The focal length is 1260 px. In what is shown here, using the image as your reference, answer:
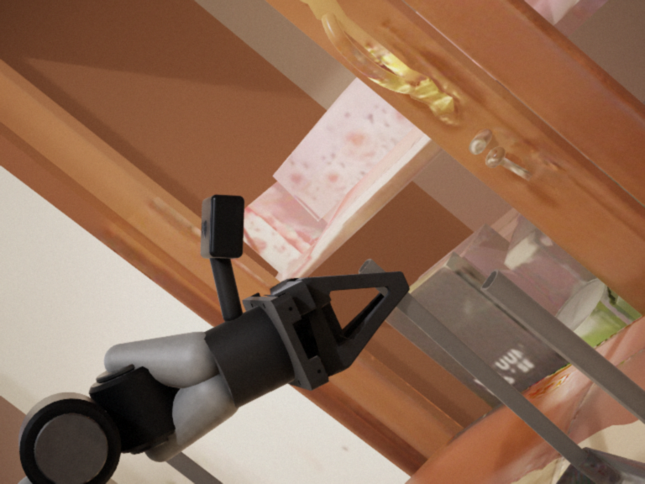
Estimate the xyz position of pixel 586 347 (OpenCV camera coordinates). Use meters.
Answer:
(0.134, 0.053, 0.637)

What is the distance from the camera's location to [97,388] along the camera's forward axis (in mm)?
845

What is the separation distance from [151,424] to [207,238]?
130 millimetres

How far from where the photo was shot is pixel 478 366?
89.4 centimetres

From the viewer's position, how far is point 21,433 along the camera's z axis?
0.812m

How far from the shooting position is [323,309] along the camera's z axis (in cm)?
85.1

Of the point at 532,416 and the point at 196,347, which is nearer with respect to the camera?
the point at 196,347

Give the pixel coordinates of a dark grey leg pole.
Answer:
[620,384]

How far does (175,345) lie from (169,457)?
0.083m

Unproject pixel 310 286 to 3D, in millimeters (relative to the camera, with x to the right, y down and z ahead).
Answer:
(-8, 29, 840)

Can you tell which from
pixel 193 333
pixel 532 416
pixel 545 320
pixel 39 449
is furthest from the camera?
pixel 532 416

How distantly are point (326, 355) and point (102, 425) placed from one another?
6.03 inches

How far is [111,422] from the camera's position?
0.811 m

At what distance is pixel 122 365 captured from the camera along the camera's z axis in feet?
2.791

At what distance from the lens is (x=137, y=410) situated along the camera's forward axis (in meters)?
0.838

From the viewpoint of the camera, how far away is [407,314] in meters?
0.883

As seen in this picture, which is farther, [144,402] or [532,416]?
[532,416]
